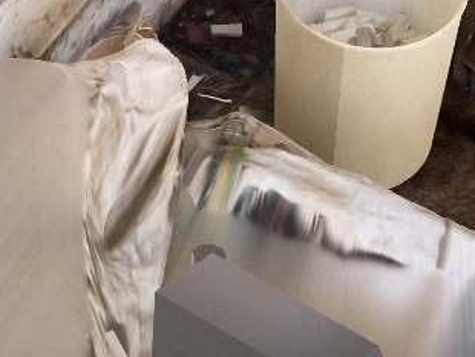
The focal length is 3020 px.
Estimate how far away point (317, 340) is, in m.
3.342
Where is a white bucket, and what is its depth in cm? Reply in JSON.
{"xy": [388, 143], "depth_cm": 405.7}
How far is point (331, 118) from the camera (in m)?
4.018
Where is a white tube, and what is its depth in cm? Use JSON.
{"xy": [351, 22], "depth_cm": 414.9}
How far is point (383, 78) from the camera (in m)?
3.936
